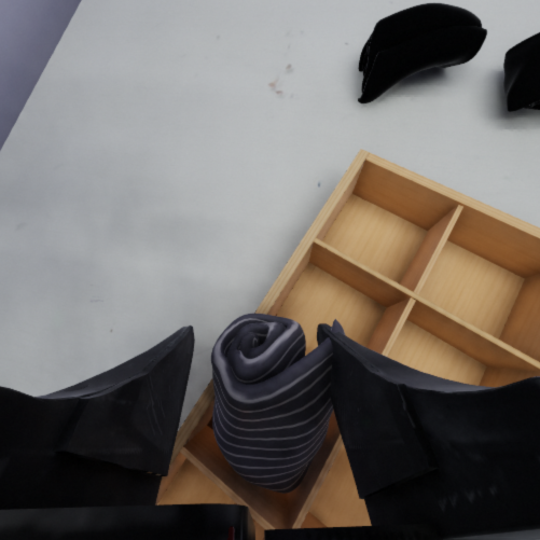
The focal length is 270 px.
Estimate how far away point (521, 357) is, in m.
0.149
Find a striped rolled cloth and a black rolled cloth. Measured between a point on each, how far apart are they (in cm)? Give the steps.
Striped rolled cloth: pixel (286, 430), depth ≈ 12.7 cm
Black rolled cloth: pixel (386, 47), depth ≈ 24.1 cm
Gap across the image ≈ 28.8 cm
Depth gap = 24.1 - 12.7 = 11.4 cm
Total distance = √(gap across the image² + depth gap²) = √(28.8² + 11.4²) = 31.0 cm
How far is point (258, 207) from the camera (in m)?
0.249
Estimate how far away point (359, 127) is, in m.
0.262
